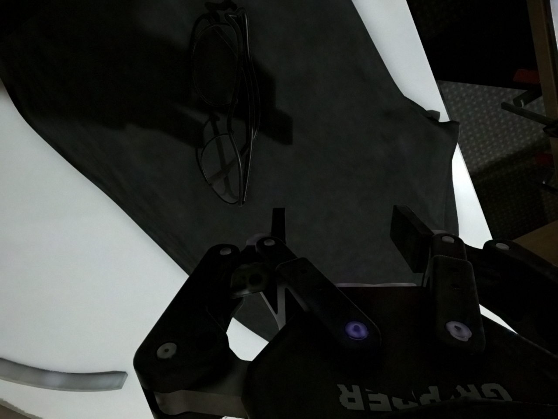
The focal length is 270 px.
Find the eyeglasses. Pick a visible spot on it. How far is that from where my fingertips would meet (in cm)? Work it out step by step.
Where the fingertips would meet: at (336, 217), depth ≈ 16.9 cm
Eyeglasses: at (210, 68), depth ≈ 18.8 cm
Forward = object depth - fingertip depth = 18.8 - 16.9 = 1.9 cm
Right of the fingertips ≈ -8.2 cm
Down from the fingertips ≈ -10.2 cm
Total distance = √(forward² + right² + down²) = √(1.9² + (-8.2)² + (-10.2)²) = 13.2 cm
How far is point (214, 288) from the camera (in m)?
0.10
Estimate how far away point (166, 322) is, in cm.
8.0
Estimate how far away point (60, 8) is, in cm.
17.8
